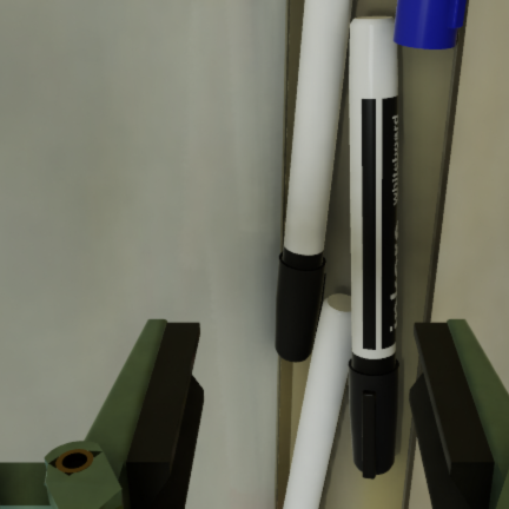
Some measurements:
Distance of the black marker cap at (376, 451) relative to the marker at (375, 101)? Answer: It comes to 4.2 inches.
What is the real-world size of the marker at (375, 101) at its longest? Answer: I'd guess 4.0 inches.
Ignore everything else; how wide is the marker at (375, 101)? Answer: Somewhere near 0.5 inches.
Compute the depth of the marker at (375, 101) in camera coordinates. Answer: 8.4 inches or so.
